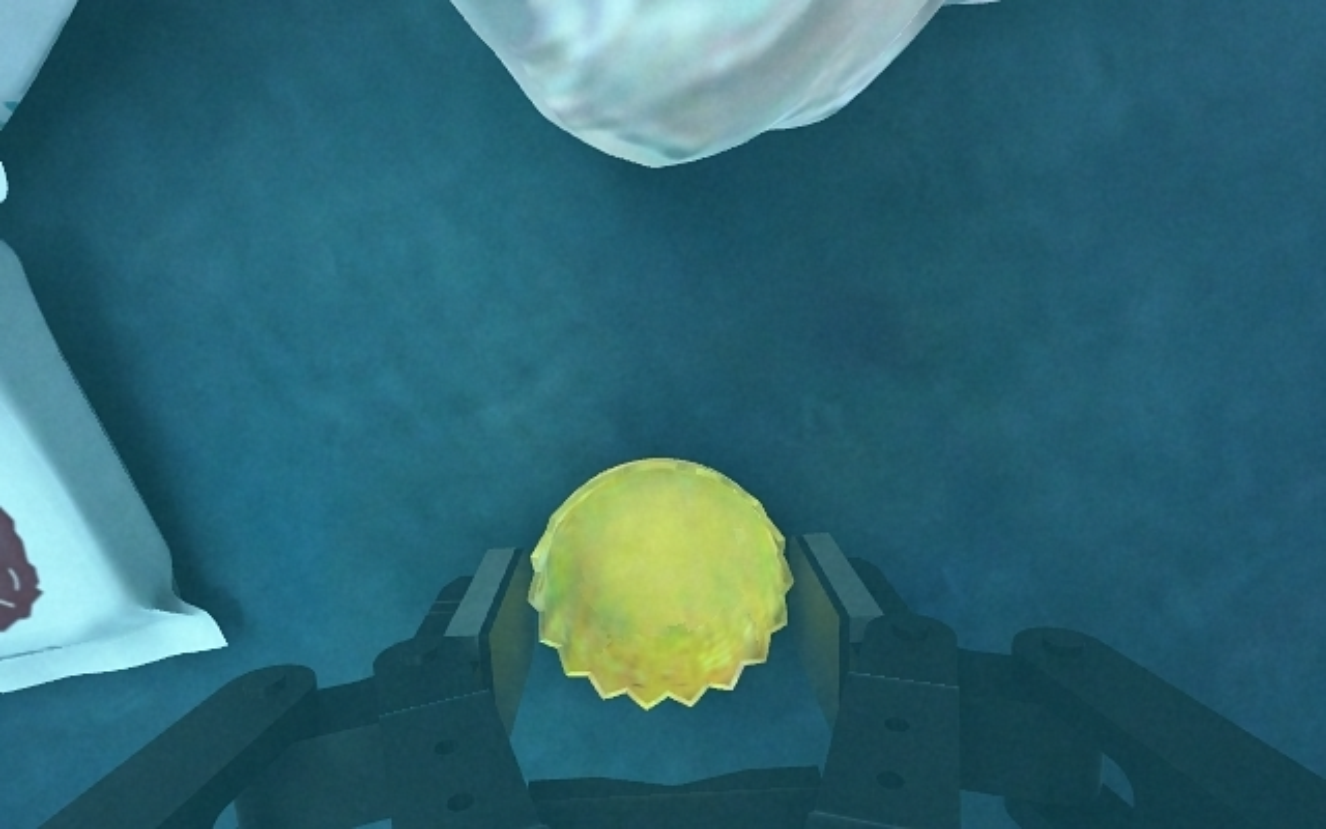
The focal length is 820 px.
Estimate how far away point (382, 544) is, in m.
0.170
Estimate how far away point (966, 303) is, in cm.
16.2
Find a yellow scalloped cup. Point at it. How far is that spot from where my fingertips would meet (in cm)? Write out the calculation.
Where the fingertips would meet: at (661, 597), depth ≈ 15.4 cm
Yellow scalloped cup: at (630, 618), depth ≈ 16.8 cm
Ahead = object depth − fingertip depth = 16.8 − 15.4 = 1.4 cm
Right of the fingertips ≈ -0.6 cm
Down from the fingertips ≈ 0.8 cm
Total distance = √(ahead² + right² + down²) = √(1.4² + (-0.6)² + 0.8²) = 1.7 cm
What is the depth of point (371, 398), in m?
0.163
